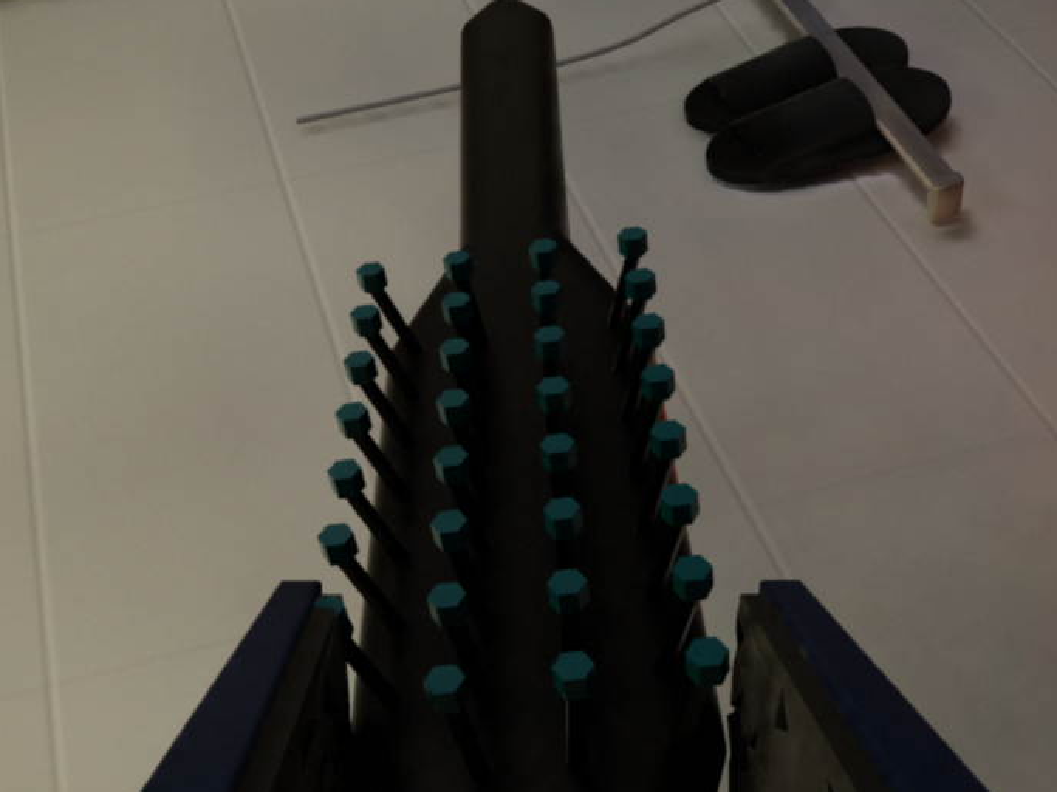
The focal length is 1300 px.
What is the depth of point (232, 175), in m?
1.470
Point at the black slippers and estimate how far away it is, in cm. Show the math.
Pixel: (836, 136)
Opposite edges: (707, 167), (874, 112)
Apparent size = sqrt((874 - 707)**2 + (167 - 112)**2) = 176 px
True size ~ 18.7 cm
Distance from the camera = focal length * true size / apparent size = 1300 * 18.7 / 176 = 138.1 cm
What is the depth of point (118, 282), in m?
1.357
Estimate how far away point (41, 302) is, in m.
1.340
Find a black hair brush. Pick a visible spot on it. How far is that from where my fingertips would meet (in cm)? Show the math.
Where the fingertips would meet: at (540, 721), depth ~ 11.9 cm
Black hair brush: at (474, 713), depth ~ 11.6 cm
Forward = object depth - fingertip depth = 11.6 - 11.9 = -0.3 cm
Right of the fingertips ~ -0.6 cm
Down from the fingertips ~ -0.1 cm
Distance = sqrt(forward**2 + right**2 + down**2) = sqrt((-0.3)**2 + (-0.6)**2 + (-0.1)**2) = 0.7 cm
